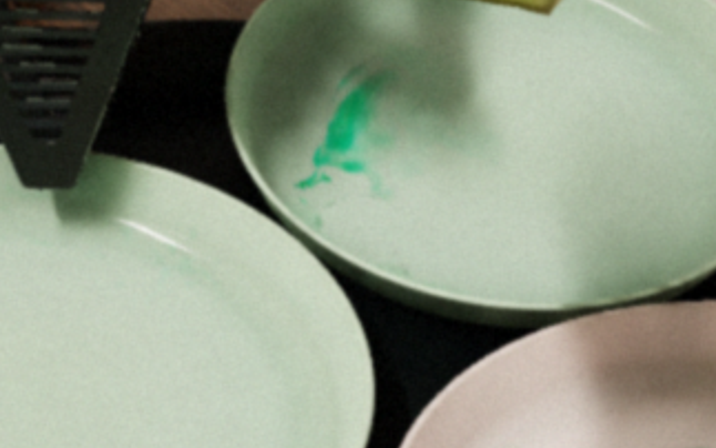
Query: Give the depth of the surface at [606, 333] relative to the camera. (Unit: inches)
Result: 15.6
Query: the depth at the surface at [353, 298], in inches?
Result: 16.7
Query: Would the surface at [464, 280] be more than 34 inches from the camera in this shot?
Result: no
Query: Estimate depth: the surface at [428, 72]. (Unit: inches)
Result: 19.5
Query: How much is the distance from the surface at [464, 280] to the surface at [428, 72], in inches?
Result: 3.8
Query: Depth of the surface at [41, 418] from the viewer, in inches?
Result: 14.1
Query: What's the 3D distance the surface at [377, 402] to the surface at [7, 80], in inches?
Result: 5.4
Query: How much distance separates the camera from the surface at [377, 402], in inches?
Result: 15.3
